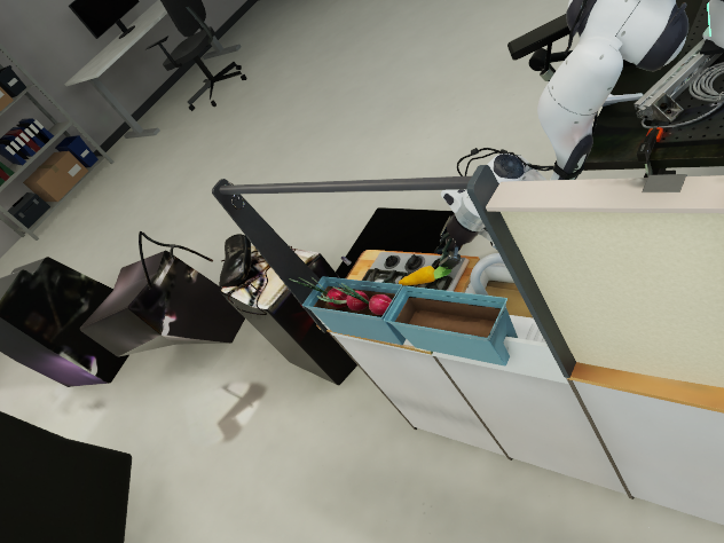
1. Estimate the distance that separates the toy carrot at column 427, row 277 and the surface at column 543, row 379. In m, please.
0.38 meters.
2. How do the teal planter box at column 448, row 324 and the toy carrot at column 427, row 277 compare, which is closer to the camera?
The teal planter box.
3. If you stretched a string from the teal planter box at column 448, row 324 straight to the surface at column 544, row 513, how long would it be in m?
0.69 meters.
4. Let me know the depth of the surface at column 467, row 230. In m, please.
1.40 meters.
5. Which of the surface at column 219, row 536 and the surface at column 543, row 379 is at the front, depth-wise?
The surface at column 543, row 379.
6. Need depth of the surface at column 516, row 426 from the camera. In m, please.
1.53 meters.
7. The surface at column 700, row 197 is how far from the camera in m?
0.72 meters.
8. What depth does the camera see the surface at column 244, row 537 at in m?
2.04 meters.
